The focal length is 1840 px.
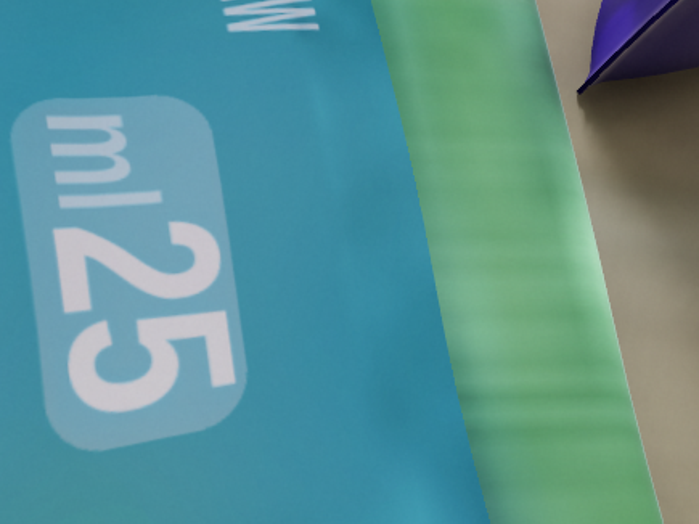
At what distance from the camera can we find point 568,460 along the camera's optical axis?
26.0 centimetres

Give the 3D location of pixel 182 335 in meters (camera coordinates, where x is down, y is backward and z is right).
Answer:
(0.010, -0.246, -0.022)

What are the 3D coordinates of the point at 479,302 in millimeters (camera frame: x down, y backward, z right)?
(6, -271, 19)

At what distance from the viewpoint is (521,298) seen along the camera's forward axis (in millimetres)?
274

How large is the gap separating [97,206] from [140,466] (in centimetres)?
4.0

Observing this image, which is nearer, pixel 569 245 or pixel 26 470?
pixel 26 470

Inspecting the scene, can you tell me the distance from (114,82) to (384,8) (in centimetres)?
5.4

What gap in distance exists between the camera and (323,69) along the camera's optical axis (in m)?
0.283

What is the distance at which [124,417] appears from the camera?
0.236m

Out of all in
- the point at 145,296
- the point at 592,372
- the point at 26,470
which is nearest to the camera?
the point at 26,470

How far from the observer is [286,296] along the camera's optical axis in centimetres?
25.6

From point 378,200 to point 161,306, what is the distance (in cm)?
4.2

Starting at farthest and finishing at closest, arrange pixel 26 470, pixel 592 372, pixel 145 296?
pixel 592 372, pixel 145 296, pixel 26 470

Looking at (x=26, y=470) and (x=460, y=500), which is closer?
(x=26, y=470)

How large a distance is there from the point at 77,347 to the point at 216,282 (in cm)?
2.4

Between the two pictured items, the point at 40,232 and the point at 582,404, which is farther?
the point at 582,404

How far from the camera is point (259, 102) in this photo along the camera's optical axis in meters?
0.274

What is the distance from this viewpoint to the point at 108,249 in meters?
0.249

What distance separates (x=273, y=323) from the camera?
0.252 metres

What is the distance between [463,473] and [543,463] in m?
0.013

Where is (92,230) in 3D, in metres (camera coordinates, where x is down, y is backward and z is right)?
(-0.004, -0.249, -0.035)

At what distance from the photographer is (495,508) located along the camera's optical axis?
0.828 ft

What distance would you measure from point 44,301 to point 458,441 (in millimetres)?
60
